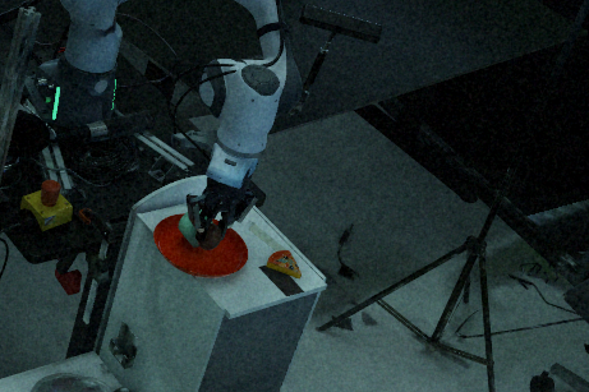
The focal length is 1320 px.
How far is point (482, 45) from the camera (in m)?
3.77
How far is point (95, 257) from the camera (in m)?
2.63
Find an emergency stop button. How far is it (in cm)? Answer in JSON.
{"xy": [47, 212], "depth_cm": 256.4}
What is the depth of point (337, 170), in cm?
437.0
